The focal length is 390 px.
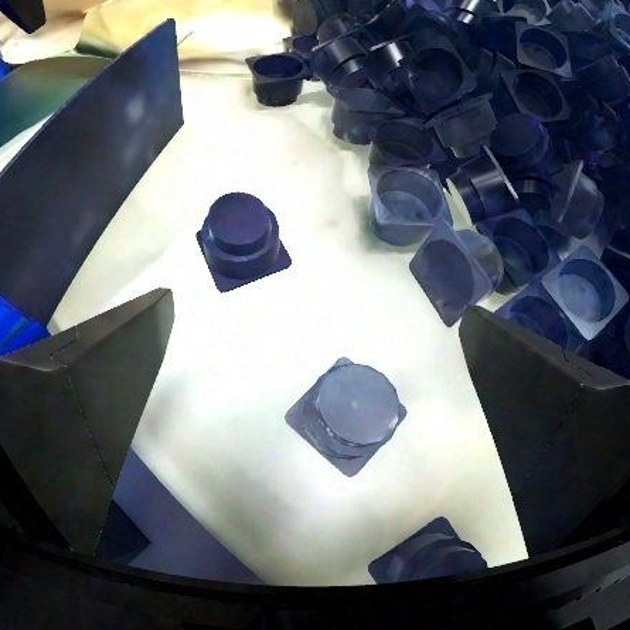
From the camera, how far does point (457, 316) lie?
190mm

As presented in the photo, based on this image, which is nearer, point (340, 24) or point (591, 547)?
point (591, 547)

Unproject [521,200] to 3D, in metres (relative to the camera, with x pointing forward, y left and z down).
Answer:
(0.214, -0.131, -0.069)

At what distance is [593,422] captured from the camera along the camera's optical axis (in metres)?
0.060

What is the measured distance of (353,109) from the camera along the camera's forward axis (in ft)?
0.704

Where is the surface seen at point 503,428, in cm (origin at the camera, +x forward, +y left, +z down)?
(9.0, -4.8, 3.0)

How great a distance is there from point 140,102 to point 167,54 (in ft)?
0.123

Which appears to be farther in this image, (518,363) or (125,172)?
(125,172)

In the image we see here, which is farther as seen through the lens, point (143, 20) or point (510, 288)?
point (143, 20)

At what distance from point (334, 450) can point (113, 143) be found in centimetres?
19.4

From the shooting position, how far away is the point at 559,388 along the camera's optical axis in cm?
7.1

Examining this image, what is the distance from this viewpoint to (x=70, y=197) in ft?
0.536

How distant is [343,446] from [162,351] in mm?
87

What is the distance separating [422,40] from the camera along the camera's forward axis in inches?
9.57

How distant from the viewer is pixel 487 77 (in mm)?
206

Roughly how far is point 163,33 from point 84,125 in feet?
0.263

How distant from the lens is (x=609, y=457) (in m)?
0.055
